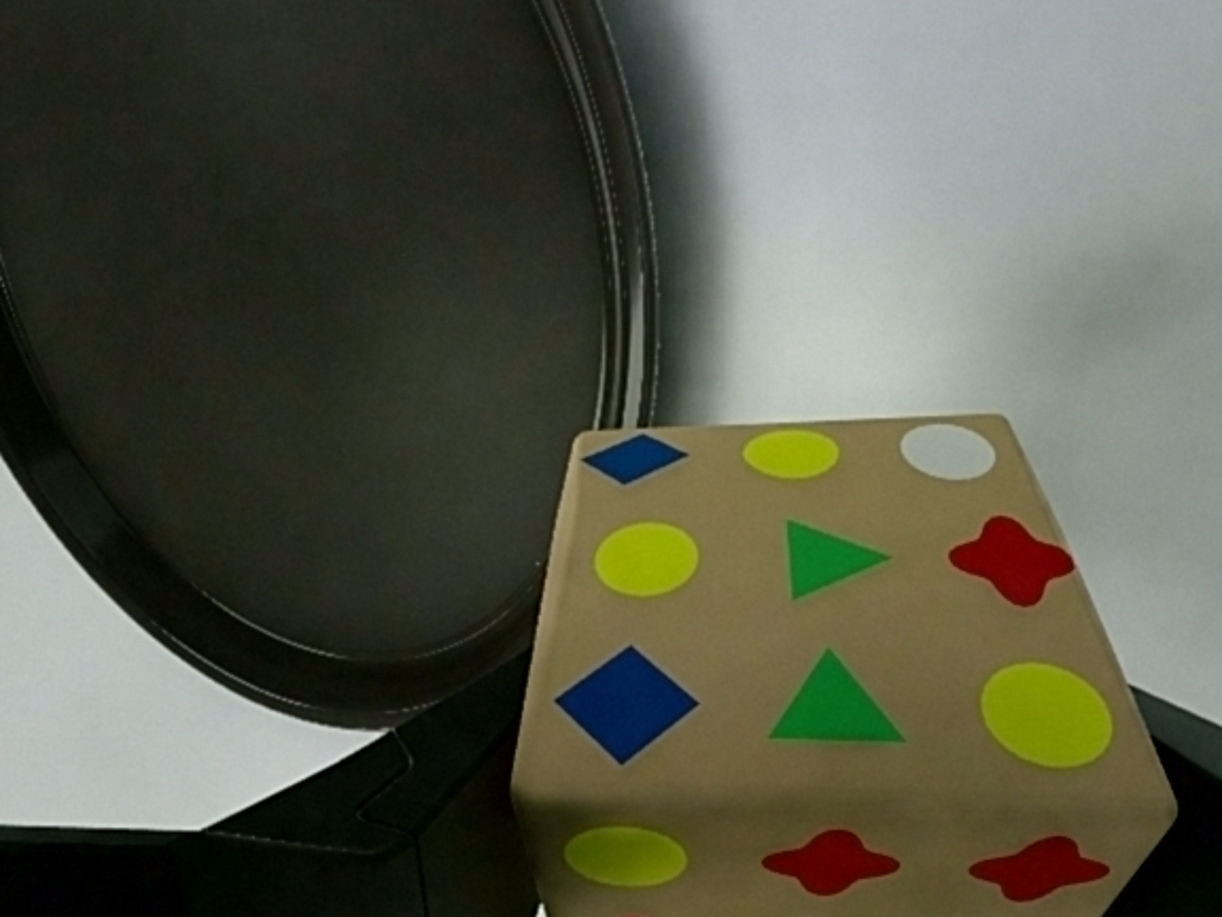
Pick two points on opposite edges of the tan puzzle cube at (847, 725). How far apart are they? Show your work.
True span ~ 5.5 cm
Opposite edges: (520, 725), (1145, 725)
Span in pixels = 1145 - 520 = 625 px
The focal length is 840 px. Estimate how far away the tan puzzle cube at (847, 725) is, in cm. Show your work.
Distance = focal length * true span / span in pixels = 840 * 5.5 / 625 = 7.4 cm
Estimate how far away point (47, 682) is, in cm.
38.0
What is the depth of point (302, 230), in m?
0.222
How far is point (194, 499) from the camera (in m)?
0.282
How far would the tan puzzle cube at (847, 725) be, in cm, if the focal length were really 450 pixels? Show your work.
Distance = focal length * true span / span in pixels = 450 * 5.5 / 625 = 4.0 cm
